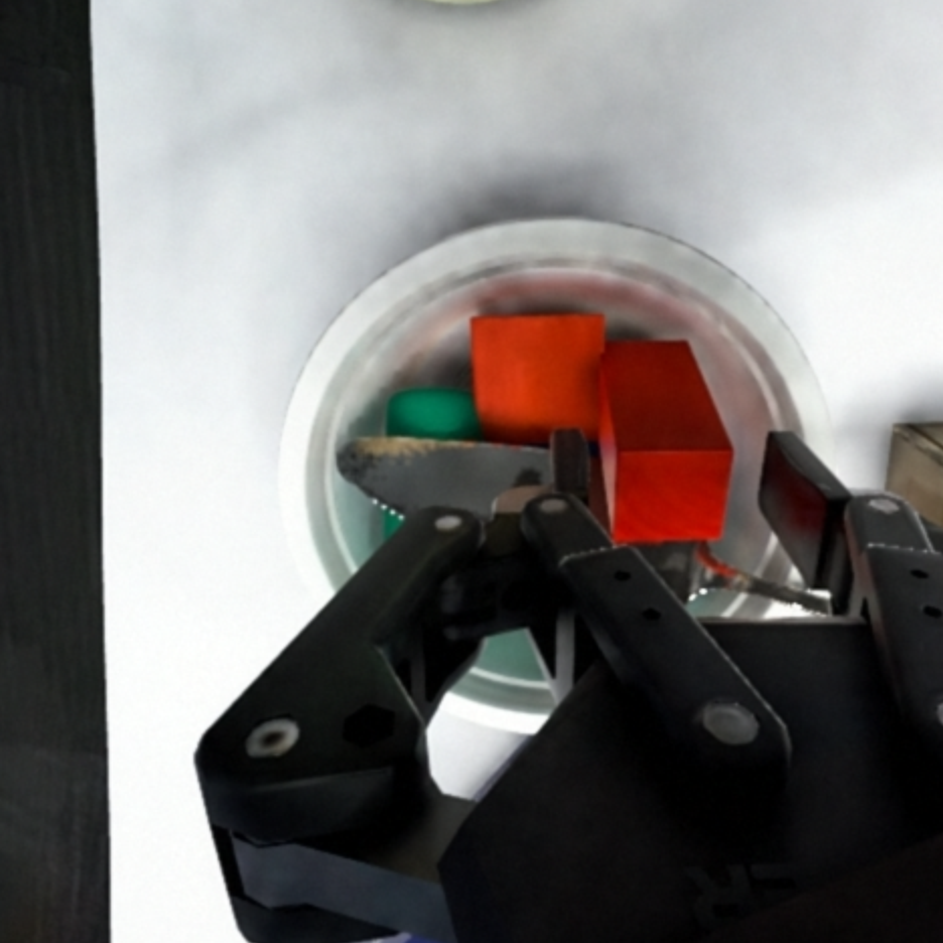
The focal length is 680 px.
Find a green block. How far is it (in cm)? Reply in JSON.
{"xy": [438, 414], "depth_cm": 20.1}
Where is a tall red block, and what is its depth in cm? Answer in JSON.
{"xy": [671, 494], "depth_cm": 16.8}
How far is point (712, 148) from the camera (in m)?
0.22
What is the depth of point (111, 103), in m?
0.21
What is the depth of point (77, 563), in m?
1.13
